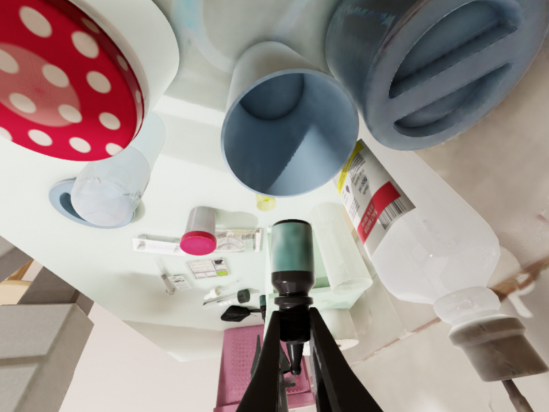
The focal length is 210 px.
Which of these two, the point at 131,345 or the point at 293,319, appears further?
the point at 131,345

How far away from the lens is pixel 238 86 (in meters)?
0.124

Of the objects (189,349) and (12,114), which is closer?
(12,114)

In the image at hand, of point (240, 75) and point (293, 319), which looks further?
point (240, 75)

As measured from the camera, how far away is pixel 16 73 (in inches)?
3.59

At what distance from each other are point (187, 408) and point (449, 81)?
5.706 feet

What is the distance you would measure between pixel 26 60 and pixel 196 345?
1021 mm

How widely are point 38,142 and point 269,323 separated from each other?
14.9 cm

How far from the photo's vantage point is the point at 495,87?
123 millimetres

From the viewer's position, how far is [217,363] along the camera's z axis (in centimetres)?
138.2

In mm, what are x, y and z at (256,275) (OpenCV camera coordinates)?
(-42, 162, 509)

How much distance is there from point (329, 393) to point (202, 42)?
0.245 meters

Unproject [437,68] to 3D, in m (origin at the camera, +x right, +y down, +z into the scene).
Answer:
(0.089, -0.076, 0.114)

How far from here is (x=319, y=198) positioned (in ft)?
1.122

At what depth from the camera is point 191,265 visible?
440mm

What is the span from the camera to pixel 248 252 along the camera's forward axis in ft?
1.422

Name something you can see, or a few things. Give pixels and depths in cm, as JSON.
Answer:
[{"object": "dark dropper bottle", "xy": [295, 307], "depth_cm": 10.2}, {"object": "white plastic tray", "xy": [144, 244], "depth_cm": 37.4}, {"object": "translucent cylinder", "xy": [329, 225], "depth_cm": 31.8}, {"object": "blue container", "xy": [283, 138], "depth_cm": 21.3}, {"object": "translucent plastic bottle", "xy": [389, 216], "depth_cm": 15.1}]

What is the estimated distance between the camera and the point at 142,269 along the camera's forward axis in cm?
43.1
